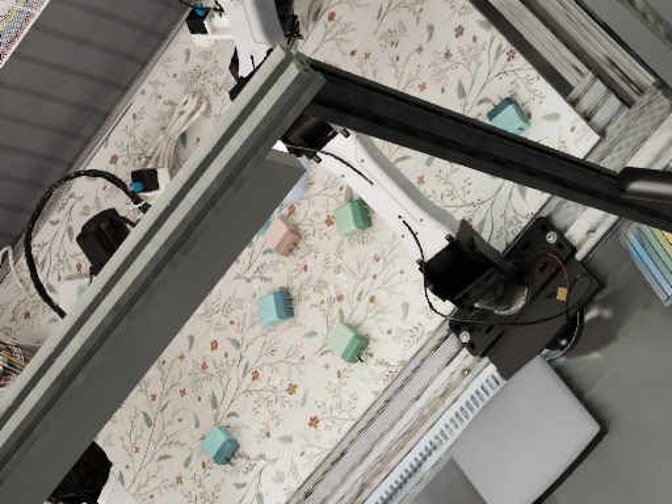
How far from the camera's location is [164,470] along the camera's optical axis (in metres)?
2.318

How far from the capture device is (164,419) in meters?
2.333

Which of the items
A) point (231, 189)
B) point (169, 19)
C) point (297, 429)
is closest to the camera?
point (231, 189)

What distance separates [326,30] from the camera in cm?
223.5

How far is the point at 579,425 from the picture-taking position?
6.153 feet

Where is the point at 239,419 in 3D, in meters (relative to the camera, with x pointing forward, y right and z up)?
(2.240, -0.144, -0.250)

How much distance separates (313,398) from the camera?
2.160 metres

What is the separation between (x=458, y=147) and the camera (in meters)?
1.173

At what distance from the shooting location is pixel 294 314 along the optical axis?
220.2 centimetres

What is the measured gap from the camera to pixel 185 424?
2305 mm

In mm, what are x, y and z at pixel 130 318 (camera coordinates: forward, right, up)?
(1089, -149, -48)

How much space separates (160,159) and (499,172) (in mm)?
1229

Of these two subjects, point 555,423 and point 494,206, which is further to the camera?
point 494,206

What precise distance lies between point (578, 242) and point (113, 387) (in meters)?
0.921

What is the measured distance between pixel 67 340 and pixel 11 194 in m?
1.495

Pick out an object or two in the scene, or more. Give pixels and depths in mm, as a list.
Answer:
- grey slab (512,467): 1920 mm
- teal plug (504,116): 1991 mm
- pink plug (281,227): 2202 mm
- bundled white cable (162,143): 2375 mm
- light green plug (340,343): 2108 mm

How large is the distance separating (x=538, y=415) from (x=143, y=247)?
0.951m

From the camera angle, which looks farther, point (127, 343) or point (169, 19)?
point (169, 19)
